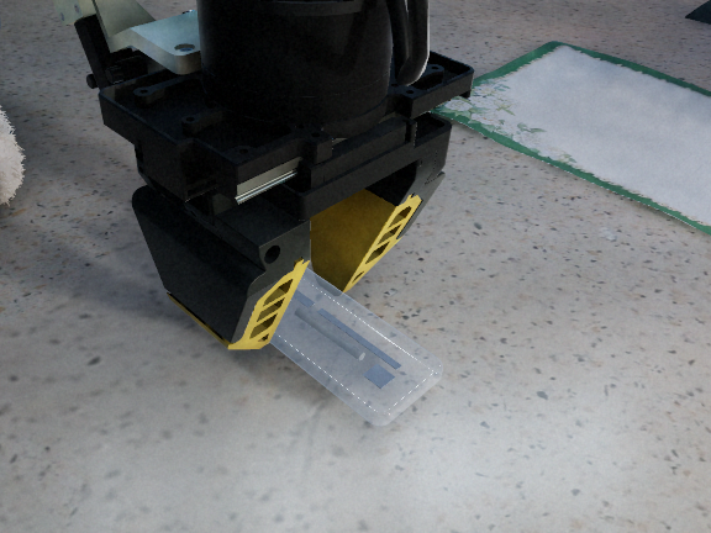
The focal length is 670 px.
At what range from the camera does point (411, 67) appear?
0.16 metres

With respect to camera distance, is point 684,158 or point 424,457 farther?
point 684,158

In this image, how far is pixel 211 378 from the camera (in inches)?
9.75

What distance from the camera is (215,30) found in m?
0.18

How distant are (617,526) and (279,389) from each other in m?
0.12

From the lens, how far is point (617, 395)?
0.26 m

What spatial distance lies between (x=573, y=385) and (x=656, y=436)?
32mm

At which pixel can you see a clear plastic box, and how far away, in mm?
[362, 370], 239 mm

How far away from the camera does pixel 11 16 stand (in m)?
0.51

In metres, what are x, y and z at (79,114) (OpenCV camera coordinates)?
(-0.166, -0.092, 0.396)

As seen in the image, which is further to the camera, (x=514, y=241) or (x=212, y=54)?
(x=514, y=241)

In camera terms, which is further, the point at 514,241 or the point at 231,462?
the point at 514,241

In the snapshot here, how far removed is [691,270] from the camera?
12.51 inches

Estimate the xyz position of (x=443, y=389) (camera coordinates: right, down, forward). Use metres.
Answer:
(0.033, 0.046, 0.252)

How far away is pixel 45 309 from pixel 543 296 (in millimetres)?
210

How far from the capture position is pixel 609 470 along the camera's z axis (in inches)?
9.06

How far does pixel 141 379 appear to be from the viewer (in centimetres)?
24.5

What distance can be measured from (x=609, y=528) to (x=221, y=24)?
0.19 metres
